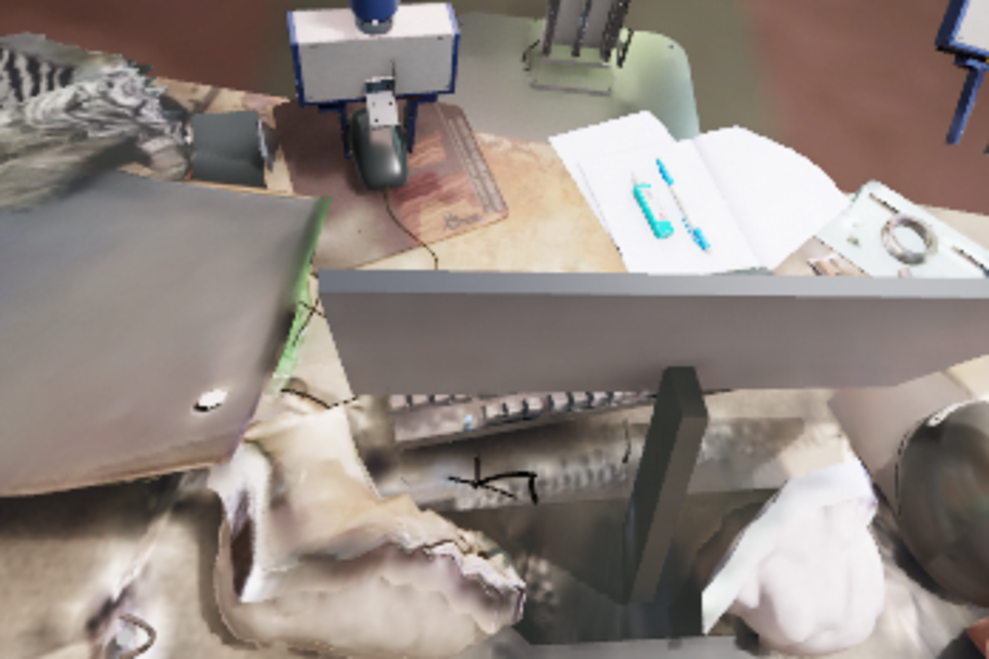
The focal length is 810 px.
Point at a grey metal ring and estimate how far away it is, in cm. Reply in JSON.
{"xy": [919, 225], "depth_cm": 99.6}
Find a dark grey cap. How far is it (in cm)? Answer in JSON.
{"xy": [947, 458], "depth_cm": 73.0}
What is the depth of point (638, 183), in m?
0.953
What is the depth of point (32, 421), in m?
0.633
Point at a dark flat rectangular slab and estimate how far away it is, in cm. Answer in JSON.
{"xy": [75, 316], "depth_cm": 68.3}
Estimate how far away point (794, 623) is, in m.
0.662
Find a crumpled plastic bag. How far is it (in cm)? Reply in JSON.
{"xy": [314, 512], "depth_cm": 65.6}
